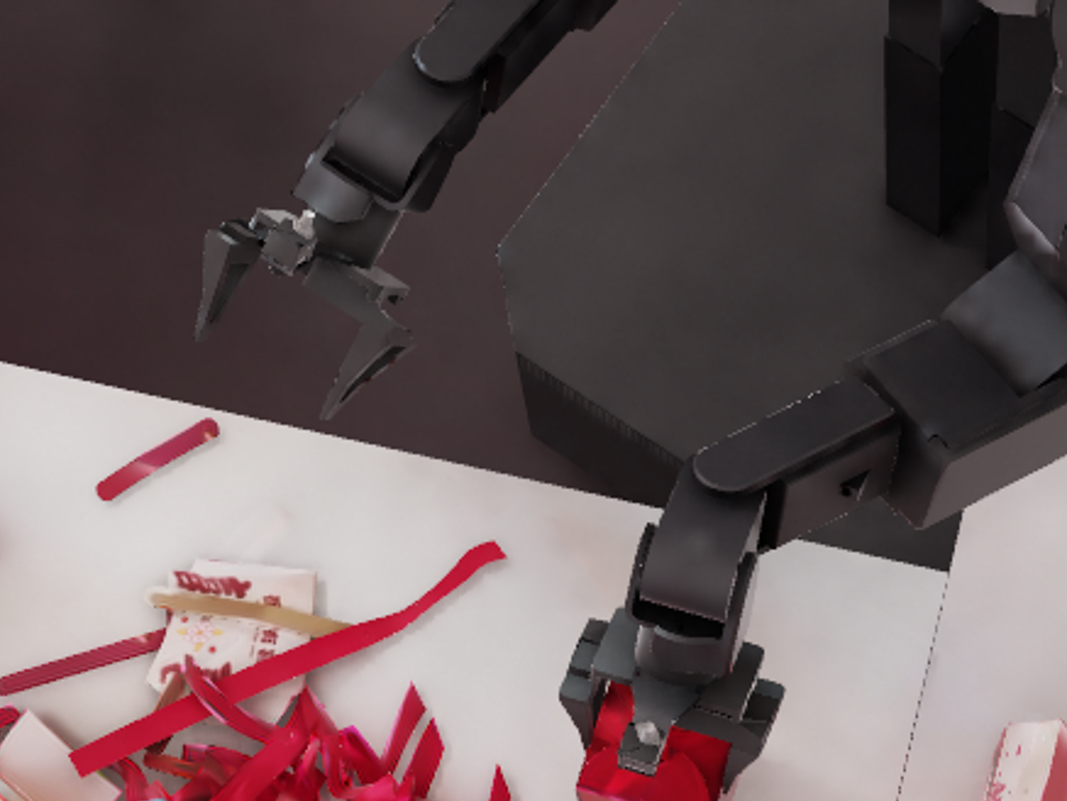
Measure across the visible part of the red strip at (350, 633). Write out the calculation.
Physical size: about 21.4 cm
Edges: (227, 698), (505, 553)
Size in pixels = sqrt((505 - 227)^2 + (698 - 553)^2) = 314 px
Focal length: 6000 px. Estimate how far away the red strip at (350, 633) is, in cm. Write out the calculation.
Depth = focal length * physical size / size in pixels = 6000 * 21.4 / 314 = 408.9 cm
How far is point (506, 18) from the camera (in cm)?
401.0
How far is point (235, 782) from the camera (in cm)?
401.8
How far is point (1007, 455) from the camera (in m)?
3.951
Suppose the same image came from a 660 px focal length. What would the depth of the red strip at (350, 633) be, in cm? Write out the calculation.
Depth = focal length * physical size / size in pixels = 660 * 21.4 / 314 = 45.0 cm
